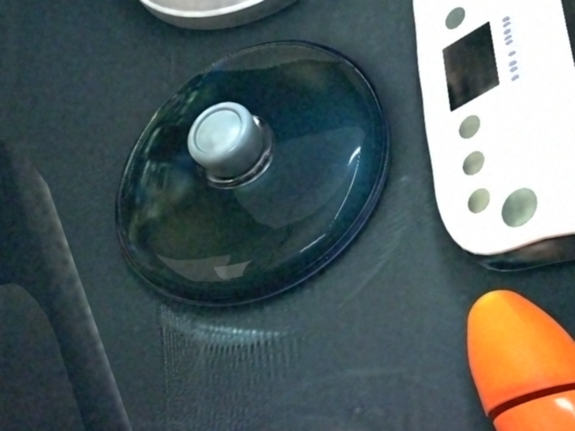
Find the depth of the spot at pixel 99,76. [centimetres]
Answer: about 53.9 cm
Can you tell how far the pot lid at 307,127 is from the camera? [centimetres]
Answer: about 45.3 cm
Work out how much farther the spot at pixel 151,166 lies from the camera than the spot at pixel 116,404 does. [centimetres]
Answer: about 31.7 cm
At what distance from the camera does the spot at pixel 195,78 appear? [centimetres]
Answer: about 49.4 cm
